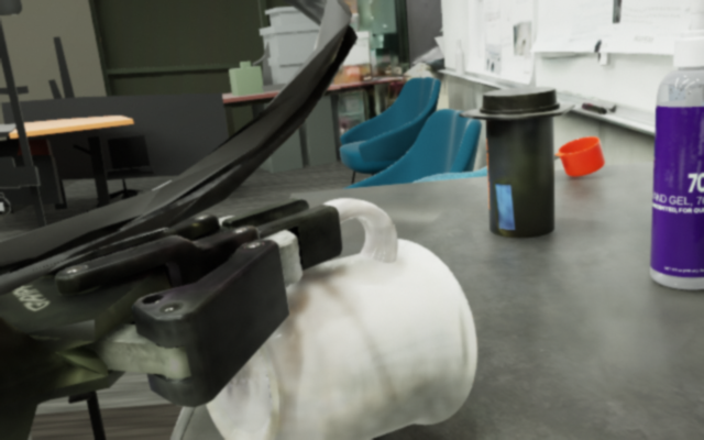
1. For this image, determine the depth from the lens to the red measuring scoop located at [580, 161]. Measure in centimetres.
The z-distance from the camera to the red measuring scoop located at [580, 161] is 80.9 cm.
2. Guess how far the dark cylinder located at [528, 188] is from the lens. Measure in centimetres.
In this image, the depth of the dark cylinder located at [528, 188] is roughly 59.3 cm.
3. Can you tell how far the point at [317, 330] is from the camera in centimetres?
From the viewpoint of this photo, the point at [317, 330] is 23.9 cm away.
